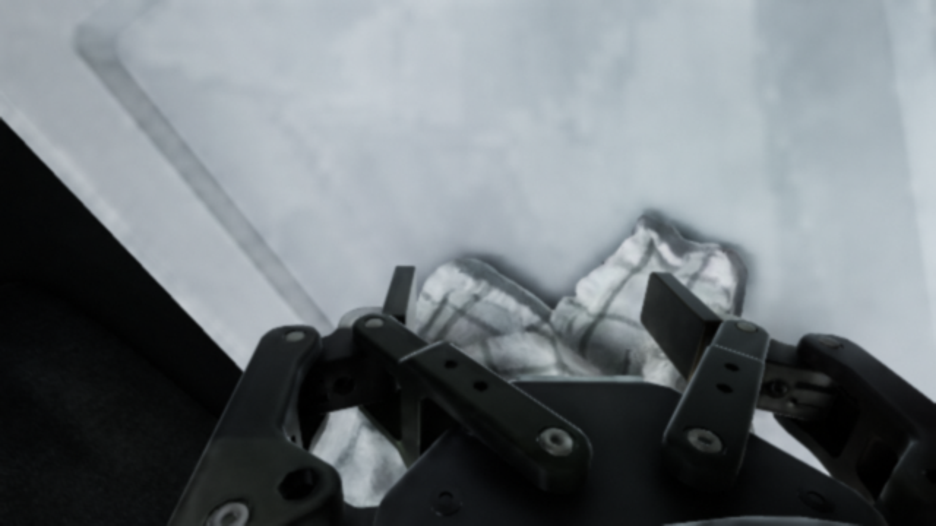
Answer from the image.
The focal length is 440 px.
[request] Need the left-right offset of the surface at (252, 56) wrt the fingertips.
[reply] left 4.5 inches
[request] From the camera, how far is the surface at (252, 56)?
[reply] 7.4 inches
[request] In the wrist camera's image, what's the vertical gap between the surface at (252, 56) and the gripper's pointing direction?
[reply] up 3.2 inches
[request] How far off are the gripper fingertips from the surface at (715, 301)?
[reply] 4.5 inches
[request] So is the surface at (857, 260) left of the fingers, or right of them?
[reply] right
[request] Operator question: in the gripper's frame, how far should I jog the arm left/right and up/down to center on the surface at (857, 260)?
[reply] right 7.2 inches; down 0.6 inches
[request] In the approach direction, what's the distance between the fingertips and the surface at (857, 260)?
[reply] 1.8 inches
